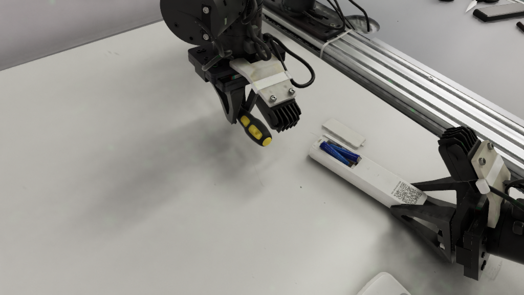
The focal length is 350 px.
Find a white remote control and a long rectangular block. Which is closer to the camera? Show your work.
White remote control: pixel (375, 182), depth ≈ 42.4 cm
Long rectangular block: pixel (507, 10), depth ≈ 76.6 cm
Compare the depths: 42.4 < 76.6
Answer: white remote control
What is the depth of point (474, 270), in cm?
34.3
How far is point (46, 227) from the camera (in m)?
0.37
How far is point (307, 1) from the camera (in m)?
0.66
